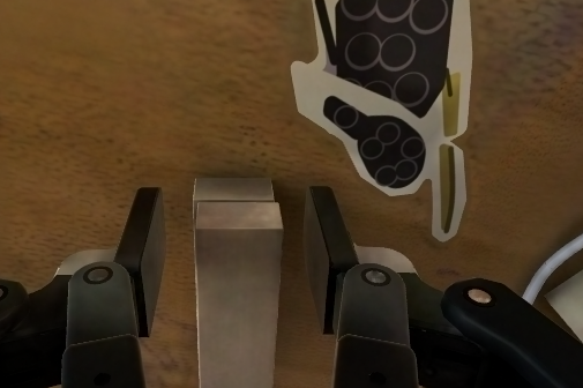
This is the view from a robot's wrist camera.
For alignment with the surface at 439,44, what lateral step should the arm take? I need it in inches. 2.3 in to the right.
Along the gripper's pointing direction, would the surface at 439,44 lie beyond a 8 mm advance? yes
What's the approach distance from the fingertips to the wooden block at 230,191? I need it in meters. 0.009 m or so.
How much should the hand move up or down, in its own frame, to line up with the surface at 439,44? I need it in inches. It's 1.8 in up.
